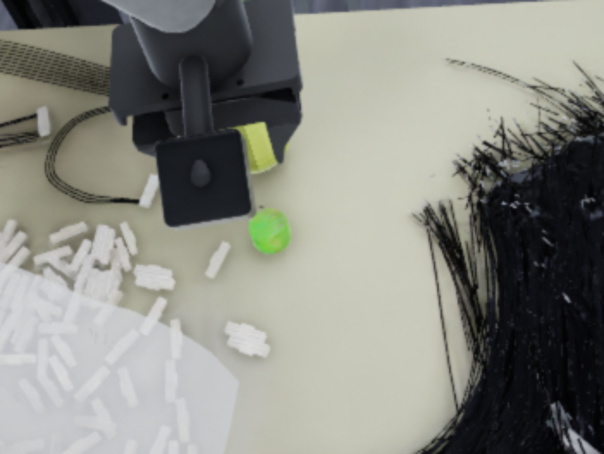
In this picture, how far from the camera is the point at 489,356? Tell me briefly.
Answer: The point at 489,356 sits about 55.6 cm away.
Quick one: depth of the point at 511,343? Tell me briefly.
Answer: That's 55.6 cm.
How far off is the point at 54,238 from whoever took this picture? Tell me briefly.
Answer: About 66.2 cm.
